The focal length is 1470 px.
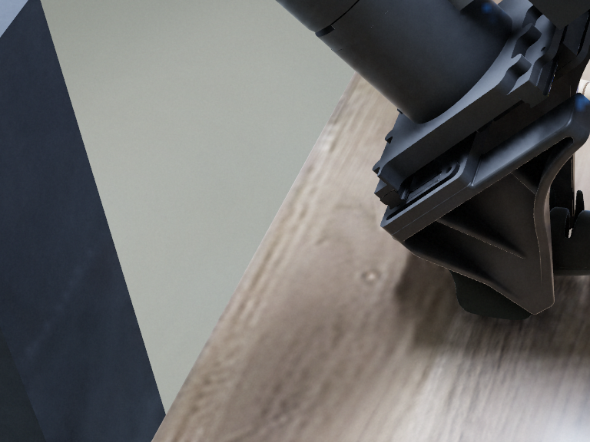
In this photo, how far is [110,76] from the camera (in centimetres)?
224.9

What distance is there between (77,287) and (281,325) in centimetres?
36.3

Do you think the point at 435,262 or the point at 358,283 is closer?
the point at 435,262

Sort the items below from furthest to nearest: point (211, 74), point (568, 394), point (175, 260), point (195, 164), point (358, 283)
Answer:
point (211, 74)
point (195, 164)
point (175, 260)
point (358, 283)
point (568, 394)

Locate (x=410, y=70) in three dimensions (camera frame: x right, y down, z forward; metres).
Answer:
(0.044, -0.058, 0.564)

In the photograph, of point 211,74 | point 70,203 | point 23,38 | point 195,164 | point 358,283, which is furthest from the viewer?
point 211,74

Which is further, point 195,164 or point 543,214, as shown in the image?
point 195,164

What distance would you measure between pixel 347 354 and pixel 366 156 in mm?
132

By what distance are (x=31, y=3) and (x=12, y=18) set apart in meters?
0.022

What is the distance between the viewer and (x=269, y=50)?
224.5 cm

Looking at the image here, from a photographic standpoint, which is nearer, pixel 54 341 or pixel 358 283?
pixel 358 283

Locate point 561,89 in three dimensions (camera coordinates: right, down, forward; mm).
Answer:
(111, -55, 615)

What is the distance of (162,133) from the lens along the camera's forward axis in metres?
2.134

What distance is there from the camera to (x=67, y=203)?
97.0cm

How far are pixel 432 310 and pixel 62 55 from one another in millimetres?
1724

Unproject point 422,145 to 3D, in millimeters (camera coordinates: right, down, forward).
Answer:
(50, -30, 576)

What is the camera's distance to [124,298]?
1.073m

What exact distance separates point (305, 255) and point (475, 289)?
0.092 metres

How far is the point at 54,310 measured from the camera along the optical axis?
3.190 feet

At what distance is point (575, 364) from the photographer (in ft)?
2.058

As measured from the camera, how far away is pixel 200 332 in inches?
72.46

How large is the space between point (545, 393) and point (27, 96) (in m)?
0.417

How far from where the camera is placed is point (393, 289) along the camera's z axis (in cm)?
67.3
